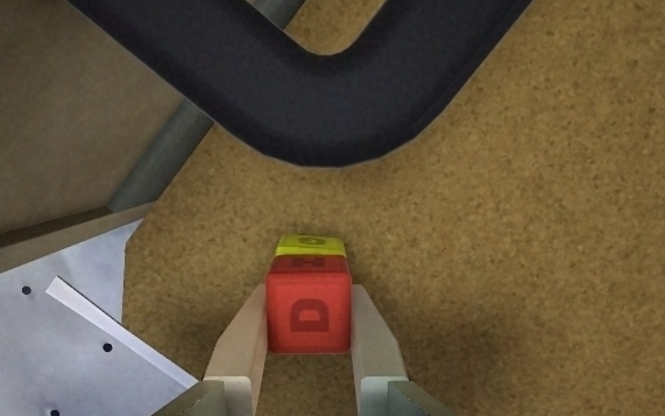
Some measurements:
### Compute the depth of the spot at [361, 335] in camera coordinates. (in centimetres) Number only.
15.7

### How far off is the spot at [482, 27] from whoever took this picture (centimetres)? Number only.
8.2

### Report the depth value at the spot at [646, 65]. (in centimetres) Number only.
23.8

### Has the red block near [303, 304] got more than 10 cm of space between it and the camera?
yes

